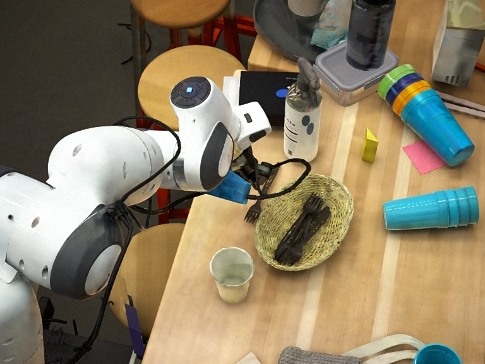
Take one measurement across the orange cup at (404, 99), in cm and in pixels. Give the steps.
Physical span ≈ 9.0 cm
Edges: (393, 110), (426, 81)
Span in the image = sqrt((426 - 393)^2 + (110 - 81)^2) = 44 px
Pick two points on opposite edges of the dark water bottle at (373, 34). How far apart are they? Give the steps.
Physical span ≈ 8.7 cm
Edges: (348, 31), (389, 36)
Span in the image = sqrt((389 - 348)^2 + (36 - 31)^2) = 41 px
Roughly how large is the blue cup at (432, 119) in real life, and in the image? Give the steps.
Physical span ≈ 16.7 cm
Edges: (412, 98), (469, 156)
Span in the image = sqrt((469 - 412)^2 + (156 - 98)^2) = 81 px
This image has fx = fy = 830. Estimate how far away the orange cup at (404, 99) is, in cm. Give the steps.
Depth = focal length * physical span / span in the image = 830 * 9.0 / 44 = 169.8 cm
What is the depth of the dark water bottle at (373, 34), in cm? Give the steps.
Depth = focal length * physical span / span in the image = 830 * 8.7 / 41 = 176.1 cm
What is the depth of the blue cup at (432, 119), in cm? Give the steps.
Depth = focal length * physical span / span in the image = 830 * 16.7 / 81 = 171.1 cm
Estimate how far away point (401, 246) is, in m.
1.601
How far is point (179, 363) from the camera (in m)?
1.463
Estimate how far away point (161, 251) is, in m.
1.818
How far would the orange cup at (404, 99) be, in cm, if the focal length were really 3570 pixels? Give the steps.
Depth = focal length * physical span / span in the image = 3570 * 9.0 / 44 = 730.2 cm
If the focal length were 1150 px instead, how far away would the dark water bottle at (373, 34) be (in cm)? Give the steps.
Depth = focal length * physical span / span in the image = 1150 * 8.7 / 41 = 244.0 cm
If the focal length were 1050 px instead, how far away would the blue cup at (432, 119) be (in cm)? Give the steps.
Depth = focal length * physical span / span in the image = 1050 * 16.7 / 81 = 216.5 cm
